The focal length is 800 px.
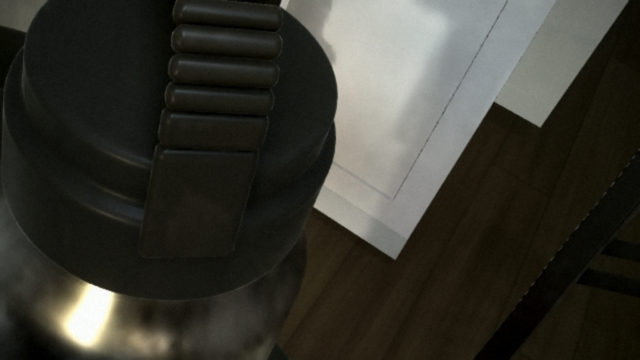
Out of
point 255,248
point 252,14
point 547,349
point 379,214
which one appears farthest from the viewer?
point 547,349

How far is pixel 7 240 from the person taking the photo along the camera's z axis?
18.1 cm

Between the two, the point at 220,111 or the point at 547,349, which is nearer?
the point at 220,111

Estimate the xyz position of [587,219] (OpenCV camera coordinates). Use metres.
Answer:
(0.235, 0.035, 0.699)

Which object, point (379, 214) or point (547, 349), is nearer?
point (379, 214)

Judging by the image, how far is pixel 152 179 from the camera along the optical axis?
0.145 m

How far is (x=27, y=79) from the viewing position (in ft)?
0.512

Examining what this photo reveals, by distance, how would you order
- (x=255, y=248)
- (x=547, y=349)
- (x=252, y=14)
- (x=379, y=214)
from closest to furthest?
(x=252, y=14) → (x=255, y=248) → (x=379, y=214) → (x=547, y=349)

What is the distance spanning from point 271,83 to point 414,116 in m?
1.133

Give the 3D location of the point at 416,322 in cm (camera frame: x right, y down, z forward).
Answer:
(17.4, 25.7, 143.9)

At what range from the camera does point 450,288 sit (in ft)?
4.992

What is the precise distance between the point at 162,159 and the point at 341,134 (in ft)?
3.971

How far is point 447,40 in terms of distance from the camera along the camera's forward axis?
3.804ft

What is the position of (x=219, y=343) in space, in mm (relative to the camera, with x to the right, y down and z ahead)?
(-23, 38, 185)

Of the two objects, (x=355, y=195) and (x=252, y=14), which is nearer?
(x=252, y=14)

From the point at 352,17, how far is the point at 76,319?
3.548 ft

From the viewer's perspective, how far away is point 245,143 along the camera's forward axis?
143 millimetres

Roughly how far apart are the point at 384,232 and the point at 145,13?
49.31 inches

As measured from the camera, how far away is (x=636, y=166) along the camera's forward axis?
0.667 metres

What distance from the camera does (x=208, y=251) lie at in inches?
6.24

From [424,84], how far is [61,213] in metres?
1.091

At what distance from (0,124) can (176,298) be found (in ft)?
1.128

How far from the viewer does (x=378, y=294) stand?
145.7 cm
